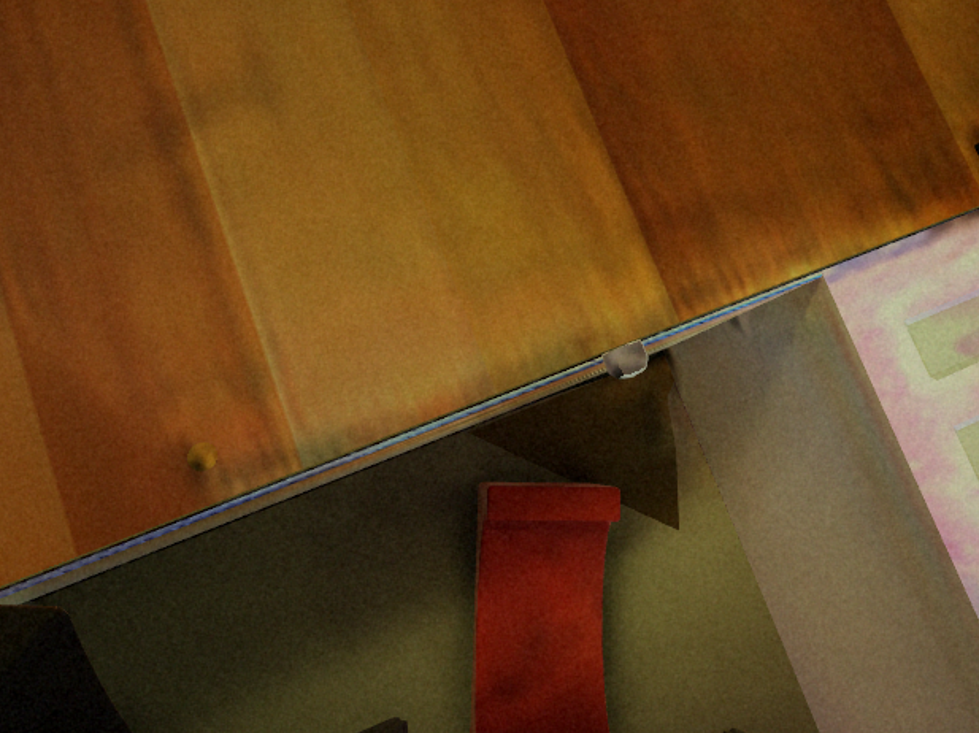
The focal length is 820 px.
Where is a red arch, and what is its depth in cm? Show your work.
Position in the image: (516, 732)
Opposite edges: (473, 632), (602, 632)
Size in pixels = 602 - 473 = 129 px
Real size ≈ 3.0 cm
Distance = focal length × real size / size in pixels = 820 × 3.0 / 129 = 19.1 cm
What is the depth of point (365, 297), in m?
0.12
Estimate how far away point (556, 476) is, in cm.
21.0
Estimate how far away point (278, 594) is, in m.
0.20
